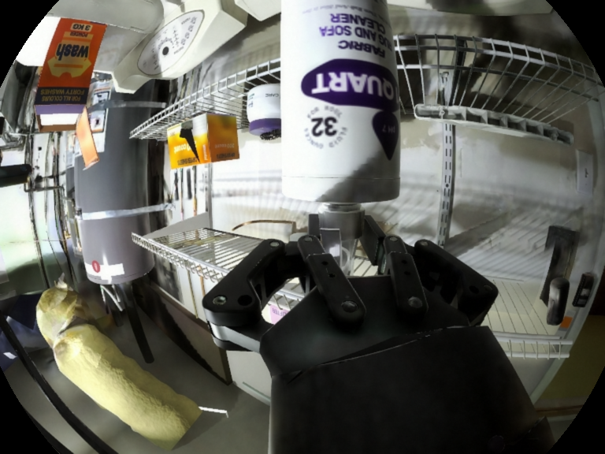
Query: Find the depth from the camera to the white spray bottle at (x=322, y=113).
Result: 10.8 cm
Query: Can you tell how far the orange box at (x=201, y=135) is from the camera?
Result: 48.0 cm
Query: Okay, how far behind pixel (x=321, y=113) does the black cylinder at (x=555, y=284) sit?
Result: 9.5 cm
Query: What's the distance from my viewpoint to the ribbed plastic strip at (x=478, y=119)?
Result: 36.2 cm
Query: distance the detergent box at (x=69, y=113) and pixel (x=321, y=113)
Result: 71.3 cm
